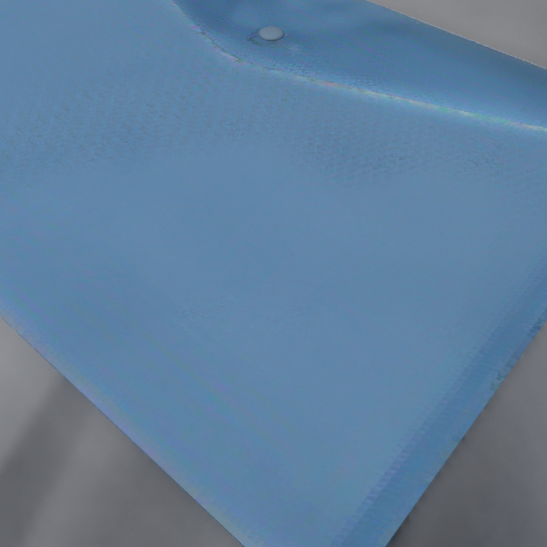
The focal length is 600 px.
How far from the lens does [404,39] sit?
11.00 inches

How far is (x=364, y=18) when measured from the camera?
292 millimetres

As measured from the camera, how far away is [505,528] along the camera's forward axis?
0.470 ft

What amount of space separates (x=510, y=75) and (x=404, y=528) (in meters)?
0.20

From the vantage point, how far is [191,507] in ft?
0.48

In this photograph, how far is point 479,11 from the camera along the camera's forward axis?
1.029 ft

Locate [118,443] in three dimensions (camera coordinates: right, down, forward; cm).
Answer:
(-4.1, 4.5, 15.8)

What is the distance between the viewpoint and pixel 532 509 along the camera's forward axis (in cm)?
14.6

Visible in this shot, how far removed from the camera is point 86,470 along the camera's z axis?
153mm

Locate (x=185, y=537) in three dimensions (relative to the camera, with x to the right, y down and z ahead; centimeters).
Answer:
(-2.1, 6.3, 14.3)

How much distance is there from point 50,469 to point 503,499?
0.12m

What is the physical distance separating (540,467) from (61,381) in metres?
0.13

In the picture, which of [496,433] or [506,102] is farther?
[506,102]

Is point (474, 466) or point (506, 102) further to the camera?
point (506, 102)

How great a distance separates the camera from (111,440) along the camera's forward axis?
159mm
